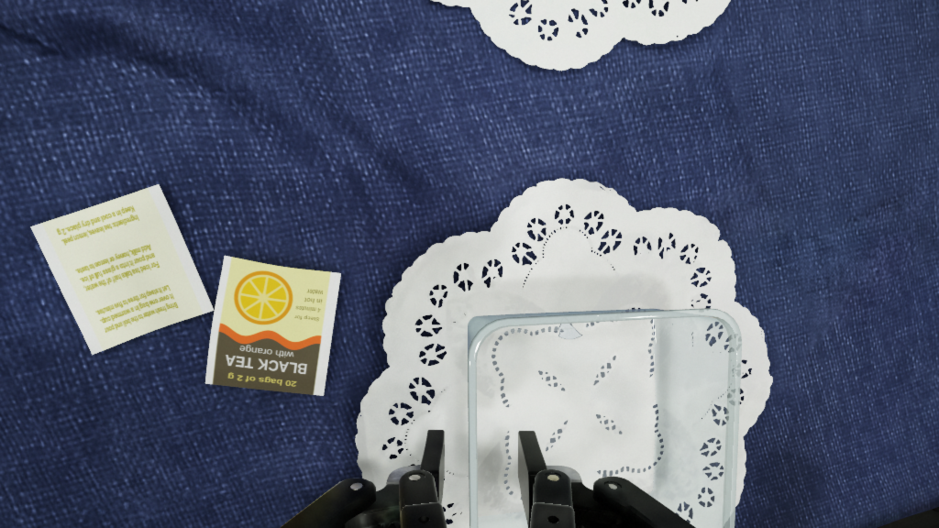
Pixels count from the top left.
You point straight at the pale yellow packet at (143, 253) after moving 0.16 m to the left and 0.09 m up.
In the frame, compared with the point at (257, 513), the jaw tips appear higher.
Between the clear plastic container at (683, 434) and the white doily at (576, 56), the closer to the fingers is the clear plastic container.
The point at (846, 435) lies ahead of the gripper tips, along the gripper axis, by 0.11 m.
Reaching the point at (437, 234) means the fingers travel 0.02 m to the left, 0.09 m up and 0.05 m forward.
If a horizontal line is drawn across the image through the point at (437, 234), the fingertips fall below it.
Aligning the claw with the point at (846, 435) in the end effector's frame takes 0.25 m to the right and 0.04 m down.
